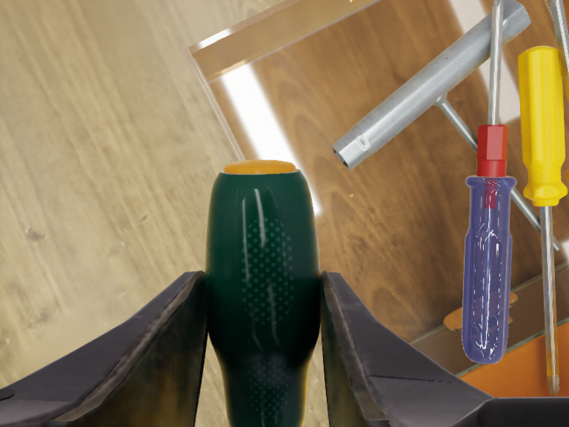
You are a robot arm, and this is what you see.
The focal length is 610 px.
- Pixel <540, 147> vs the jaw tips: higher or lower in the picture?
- Higher.
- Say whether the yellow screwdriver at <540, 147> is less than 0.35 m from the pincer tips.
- Yes.
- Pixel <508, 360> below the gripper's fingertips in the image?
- Yes.
